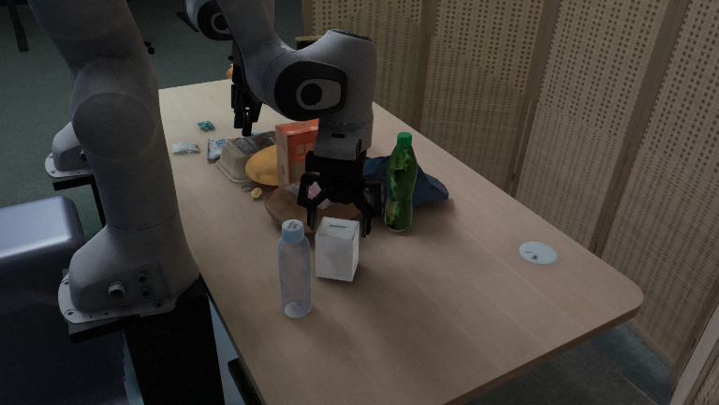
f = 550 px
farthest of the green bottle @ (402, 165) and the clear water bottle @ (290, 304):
the green bottle
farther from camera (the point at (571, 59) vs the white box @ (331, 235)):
the point at (571, 59)
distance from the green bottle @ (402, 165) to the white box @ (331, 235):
201 millimeters
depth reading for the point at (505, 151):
2345 millimeters
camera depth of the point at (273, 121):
1554 millimeters
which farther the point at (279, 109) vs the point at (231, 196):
the point at (231, 196)
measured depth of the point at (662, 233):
1717 millimeters
